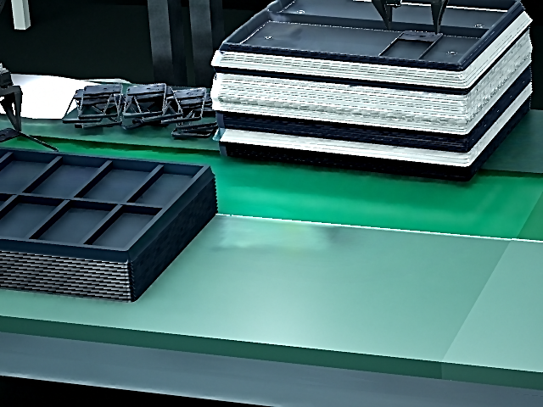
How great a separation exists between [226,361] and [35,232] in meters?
0.41

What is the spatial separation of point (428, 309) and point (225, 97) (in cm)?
76.4

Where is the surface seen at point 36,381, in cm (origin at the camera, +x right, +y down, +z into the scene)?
(-52.6, 39.9, 486.3)

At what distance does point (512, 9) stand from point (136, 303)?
101.5 centimetres

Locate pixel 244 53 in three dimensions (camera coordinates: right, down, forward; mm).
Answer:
(-49, -275, 3983)

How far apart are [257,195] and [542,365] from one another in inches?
33.59

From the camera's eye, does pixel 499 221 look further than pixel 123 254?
Yes

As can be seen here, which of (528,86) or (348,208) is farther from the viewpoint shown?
(528,86)

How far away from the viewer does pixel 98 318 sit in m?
3.48

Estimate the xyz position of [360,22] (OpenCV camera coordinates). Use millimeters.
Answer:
(167, -341, 4088)

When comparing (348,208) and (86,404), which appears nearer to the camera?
(348,208)

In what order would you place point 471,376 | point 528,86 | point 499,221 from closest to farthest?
point 471,376
point 499,221
point 528,86

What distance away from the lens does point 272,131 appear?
4015 mm

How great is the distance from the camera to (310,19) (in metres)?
4.13

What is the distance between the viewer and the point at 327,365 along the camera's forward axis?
334.1cm

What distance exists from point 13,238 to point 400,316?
65.5 centimetres

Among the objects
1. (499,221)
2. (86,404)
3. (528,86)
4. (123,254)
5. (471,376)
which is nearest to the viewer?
(471,376)

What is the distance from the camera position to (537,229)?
3.72m

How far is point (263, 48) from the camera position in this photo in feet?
13.02

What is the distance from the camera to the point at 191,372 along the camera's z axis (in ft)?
11.38

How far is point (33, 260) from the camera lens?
11.671 ft

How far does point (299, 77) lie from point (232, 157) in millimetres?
245

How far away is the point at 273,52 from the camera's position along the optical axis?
396.3 cm
